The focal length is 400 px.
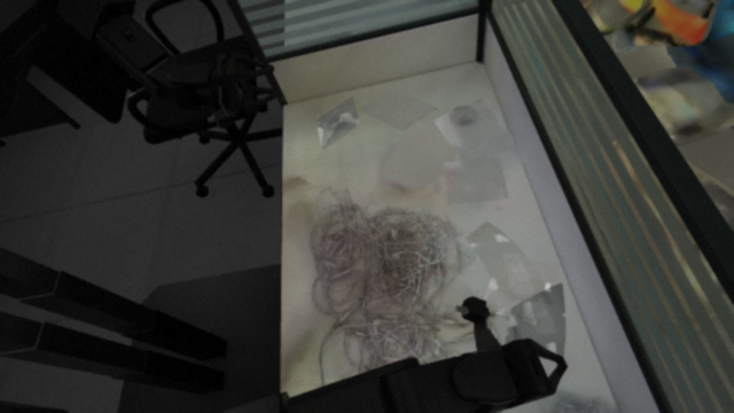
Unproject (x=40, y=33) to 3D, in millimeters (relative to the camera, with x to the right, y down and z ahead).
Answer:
(-538, -284, 652)

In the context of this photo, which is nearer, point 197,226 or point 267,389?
point 267,389

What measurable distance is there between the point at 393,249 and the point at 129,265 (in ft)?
5.050

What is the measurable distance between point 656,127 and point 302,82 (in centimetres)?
75.5

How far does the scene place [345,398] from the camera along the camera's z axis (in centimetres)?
41.5

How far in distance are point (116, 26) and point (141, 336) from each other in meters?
0.692

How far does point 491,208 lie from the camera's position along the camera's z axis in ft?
2.467

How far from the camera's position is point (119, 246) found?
1841 mm

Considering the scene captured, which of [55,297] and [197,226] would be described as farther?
[197,226]

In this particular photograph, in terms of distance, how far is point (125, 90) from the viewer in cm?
149.3

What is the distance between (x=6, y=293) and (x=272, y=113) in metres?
1.555

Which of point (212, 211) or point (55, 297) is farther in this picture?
point (212, 211)

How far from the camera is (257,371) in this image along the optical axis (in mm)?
1180

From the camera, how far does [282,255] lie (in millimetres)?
788

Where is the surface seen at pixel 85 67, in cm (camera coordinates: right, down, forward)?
(-94.7, -46.9, 133.1)

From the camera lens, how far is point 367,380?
0.423 metres

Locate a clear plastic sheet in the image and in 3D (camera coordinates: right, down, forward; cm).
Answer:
(537, 275), at (27.7, 11.3, 64.3)

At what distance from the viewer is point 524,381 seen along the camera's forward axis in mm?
467
